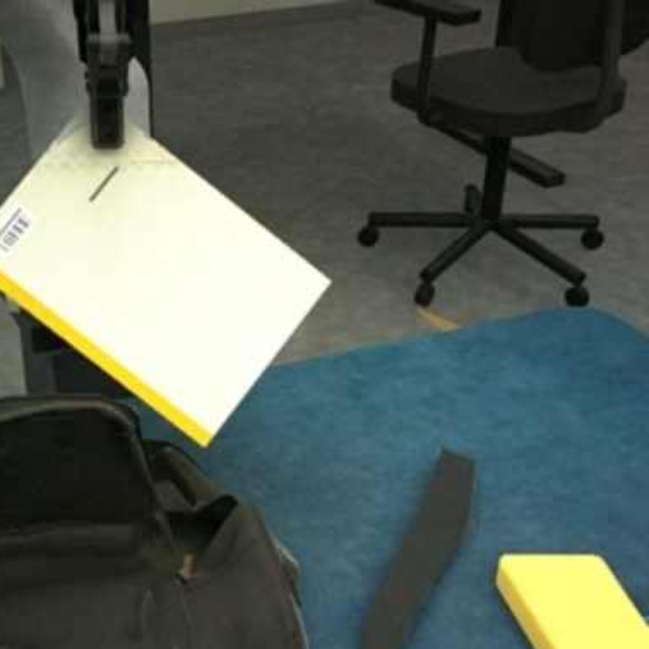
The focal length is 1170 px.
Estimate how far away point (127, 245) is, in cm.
79.9
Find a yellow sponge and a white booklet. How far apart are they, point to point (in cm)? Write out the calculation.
Yellow sponge: pixel (572, 622), depth ≈ 74.8 cm
White booklet: pixel (187, 326), depth ≈ 80.3 cm
Offset in the image plane ≈ 31.5 cm
Depth offset = 80.3 − 74.8 = 5.5 cm
Straight-line distance = √(offset in the image plane² + depth offset²) = √(31.5² + 5.5²) = 32.0 cm
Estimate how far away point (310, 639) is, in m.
0.775
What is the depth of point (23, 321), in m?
1.124
